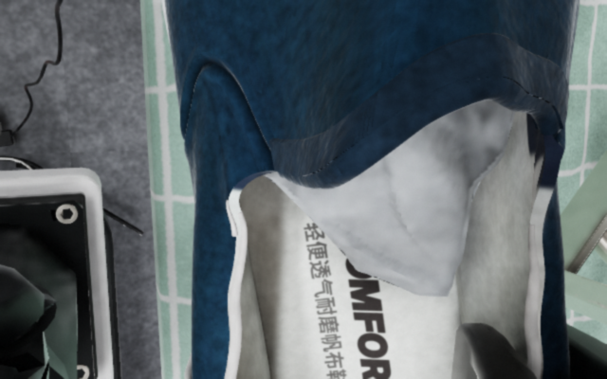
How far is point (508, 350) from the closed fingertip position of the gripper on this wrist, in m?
0.023

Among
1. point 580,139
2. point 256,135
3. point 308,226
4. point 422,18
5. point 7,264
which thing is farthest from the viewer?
point 580,139

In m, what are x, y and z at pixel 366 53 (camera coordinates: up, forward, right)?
(0.016, 0.060, 0.007)

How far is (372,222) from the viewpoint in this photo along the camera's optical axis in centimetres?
10.9

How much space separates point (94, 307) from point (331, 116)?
19.5 centimetres

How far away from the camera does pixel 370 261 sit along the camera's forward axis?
4.70 inches

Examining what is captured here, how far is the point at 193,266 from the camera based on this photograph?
9.7cm

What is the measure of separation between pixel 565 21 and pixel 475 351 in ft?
0.196

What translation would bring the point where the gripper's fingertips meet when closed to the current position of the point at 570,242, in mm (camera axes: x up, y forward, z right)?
(16, 96, 65)

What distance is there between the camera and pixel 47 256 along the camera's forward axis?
0.194m

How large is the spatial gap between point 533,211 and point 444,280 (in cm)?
4.6

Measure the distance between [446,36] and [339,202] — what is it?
0.055m

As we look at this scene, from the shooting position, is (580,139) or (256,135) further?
(580,139)

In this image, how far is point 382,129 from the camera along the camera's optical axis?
2.09 inches

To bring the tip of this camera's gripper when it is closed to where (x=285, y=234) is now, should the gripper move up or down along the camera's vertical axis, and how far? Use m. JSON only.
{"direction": "up", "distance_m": 0.026}

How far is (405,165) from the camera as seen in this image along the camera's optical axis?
95 mm

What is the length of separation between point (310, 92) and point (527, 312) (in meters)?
0.054

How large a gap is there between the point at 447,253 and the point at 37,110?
914mm

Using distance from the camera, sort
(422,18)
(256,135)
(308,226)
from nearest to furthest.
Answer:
(422,18), (256,135), (308,226)

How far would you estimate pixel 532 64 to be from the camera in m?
0.060

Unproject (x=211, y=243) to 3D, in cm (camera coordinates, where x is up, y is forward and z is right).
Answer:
(-1.0, 9.4, -1.7)

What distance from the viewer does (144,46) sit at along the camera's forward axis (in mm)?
233

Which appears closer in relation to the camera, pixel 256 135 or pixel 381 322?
pixel 256 135

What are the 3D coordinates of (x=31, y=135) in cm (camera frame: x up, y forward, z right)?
(9.1, 88.0, -46.2)

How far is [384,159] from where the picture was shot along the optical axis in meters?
0.097

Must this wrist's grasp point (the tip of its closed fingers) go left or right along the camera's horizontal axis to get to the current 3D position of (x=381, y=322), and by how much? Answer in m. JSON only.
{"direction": "left", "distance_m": 0.025}

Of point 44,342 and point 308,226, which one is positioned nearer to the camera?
point 44,342
